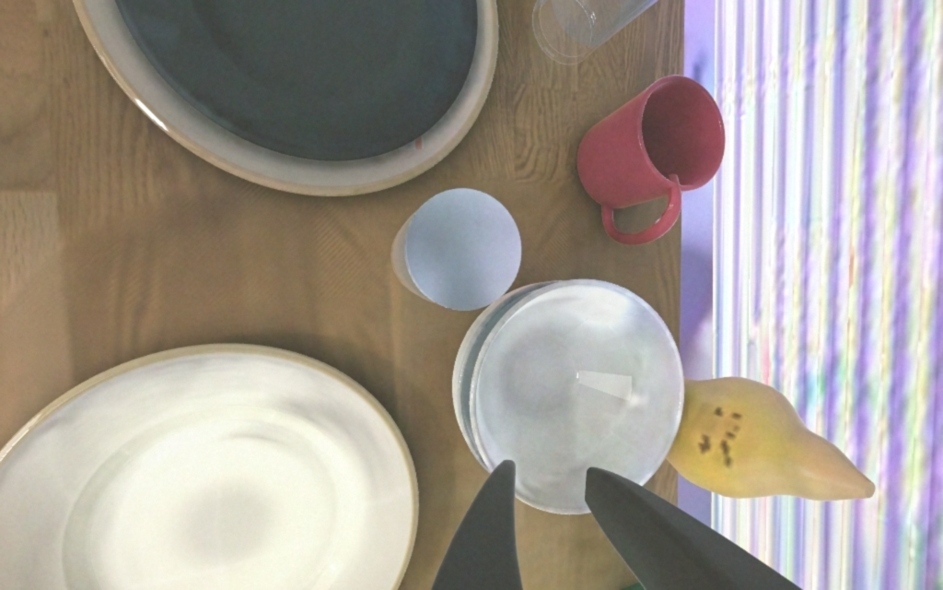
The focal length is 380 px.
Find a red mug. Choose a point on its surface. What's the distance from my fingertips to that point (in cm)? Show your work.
Where the fingertips would meet: at (556, 481), depth ≈ 14.1 cm
Red mug: at (670, 147), depth ≈ 33.4 cm
Ahead = object depth - fingertip depth = 33.4 - 14.1 = 19.3 cm
Right of the fingertips ≈ 14.3 cm
Down from the fingertips ≈ -19.7 cm
Straight-line distance = sqrt(ahead^2 + right^2 + down^2) = sqrt(19.3^2 + 14.3^2 + (-19.7)^2) = 31.1 cm
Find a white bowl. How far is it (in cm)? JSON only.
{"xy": [597, 392], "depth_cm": 31.4}
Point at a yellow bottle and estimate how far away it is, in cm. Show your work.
Location: (760, 458)
Opposite edges: (765, 496), (787, 398)
Size in the image = sqrt((787 - 765)^2 + (496 - 398)^2) = 100 px
Real size ≈ 6.2 cm
Distance = focal length * real size / size in the image = 380 * 6.2 / 100 = 23.6 cm
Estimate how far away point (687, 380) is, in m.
0.302
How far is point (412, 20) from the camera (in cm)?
28.0
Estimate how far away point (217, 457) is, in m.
0.263
